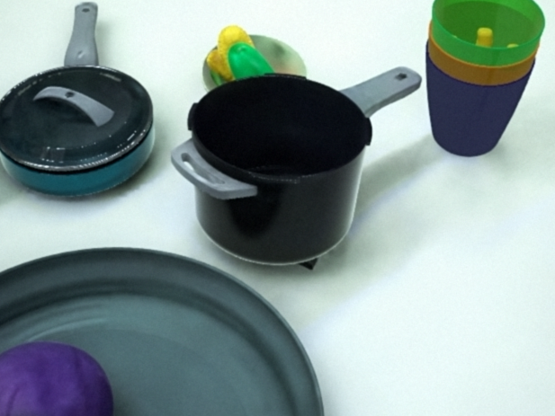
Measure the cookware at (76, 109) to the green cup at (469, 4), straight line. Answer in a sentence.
I get 29.2 cm.
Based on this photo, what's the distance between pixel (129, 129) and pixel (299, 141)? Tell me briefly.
approx 12.0 cm
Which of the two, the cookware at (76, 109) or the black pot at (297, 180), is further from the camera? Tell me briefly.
The cookware, by depth.
